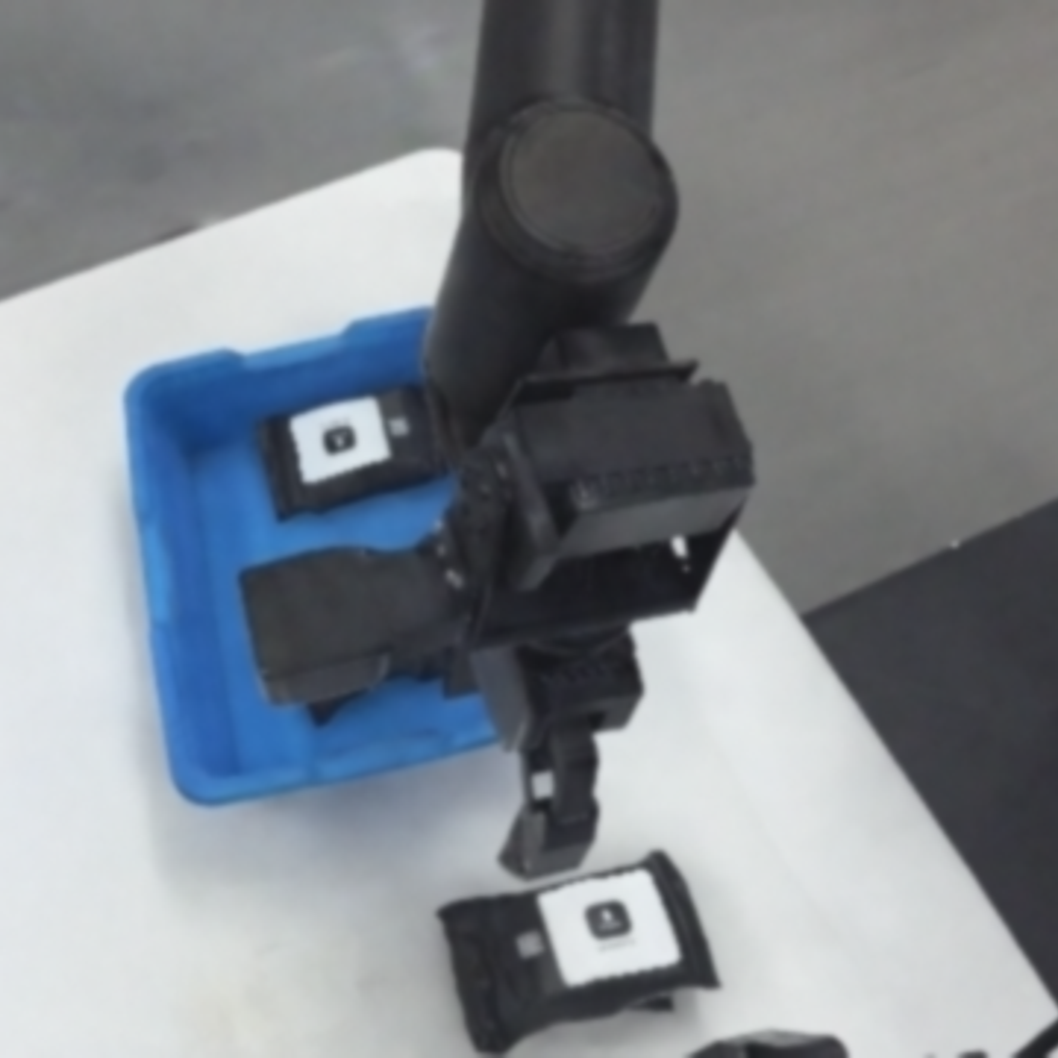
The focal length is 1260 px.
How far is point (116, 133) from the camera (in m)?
2.22
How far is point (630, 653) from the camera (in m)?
0.50
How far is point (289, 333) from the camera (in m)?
0.97
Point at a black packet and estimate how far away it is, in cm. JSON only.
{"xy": [598, 944], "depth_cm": 66.1}
